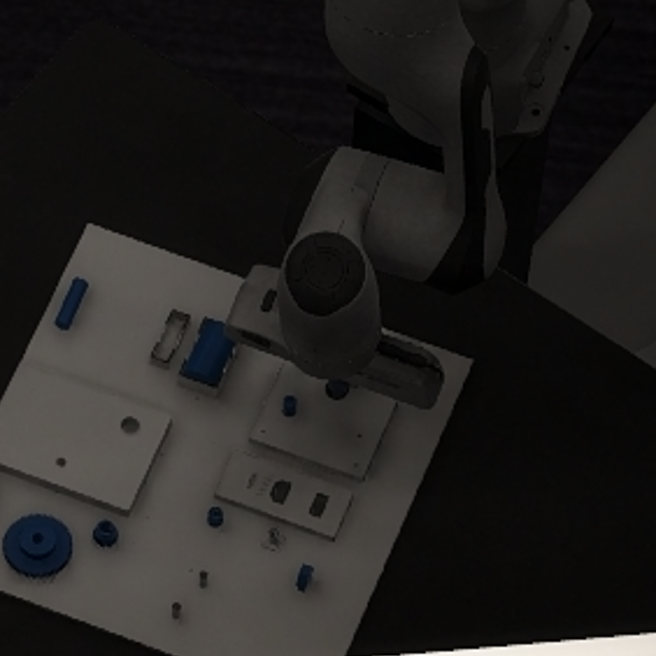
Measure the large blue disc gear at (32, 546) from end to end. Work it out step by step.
Physical size ≈ 6.2 cm
Edge pixels: (2, 546), (72, 546)
Size in pixels = 72 - 2 = 70 px
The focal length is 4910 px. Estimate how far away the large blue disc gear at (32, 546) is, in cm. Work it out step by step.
Depth = focal length * physical size / size in pixels = 4910 * 6.2 / 70 = 434.9 cm
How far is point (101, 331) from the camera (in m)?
4.539
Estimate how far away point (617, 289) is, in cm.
515.0
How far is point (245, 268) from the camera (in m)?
4.574
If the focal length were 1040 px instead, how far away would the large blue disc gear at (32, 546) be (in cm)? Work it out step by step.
Depth = focal length * physical size / size in pixels = 1040 * 6.2 / 70 = 92.1 cm
